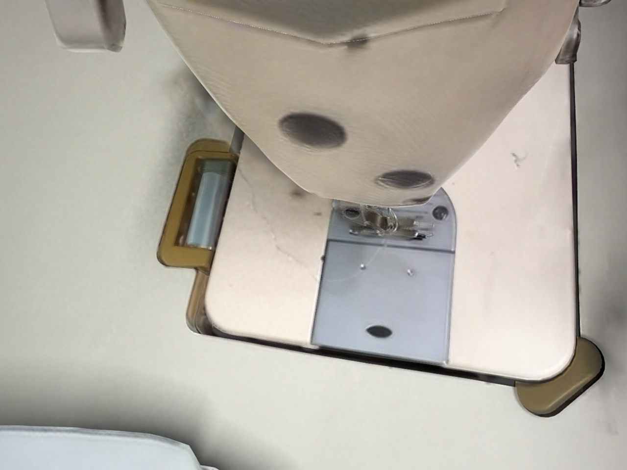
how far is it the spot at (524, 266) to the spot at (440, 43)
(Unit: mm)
The actual distance between the spot at (524, 266) and the spot at (440, 43) is close to 160 mm.
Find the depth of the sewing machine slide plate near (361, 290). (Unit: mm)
From the lens, the sewing machine slide plate near (361, 290) is about 219 mm away.
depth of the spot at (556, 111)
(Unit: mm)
The photo places the spot at (556, 111) at a depth of 235 mm.
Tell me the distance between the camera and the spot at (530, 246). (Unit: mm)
The camera sees the spot at (530, 246) at a depth of 213 mm.
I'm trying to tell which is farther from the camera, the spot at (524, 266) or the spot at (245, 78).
Of the spot at (524, 266) and the spot at (245, 78), the more distant from the viewpoint is the spot at (524, 266).
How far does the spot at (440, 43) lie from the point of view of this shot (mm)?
The spot at (440, 43) appears at a camera distance of 78 mm.
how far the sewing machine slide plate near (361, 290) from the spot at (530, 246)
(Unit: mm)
Between the sewing machine slide plate near (361, 290) and the spot at (530, 246), the distance is 83 mm.
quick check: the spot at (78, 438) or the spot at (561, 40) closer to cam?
Of the two, the spot at (78, 438) and the spot at (561, 40), the one nearest the camera is the spot at (561, 40).
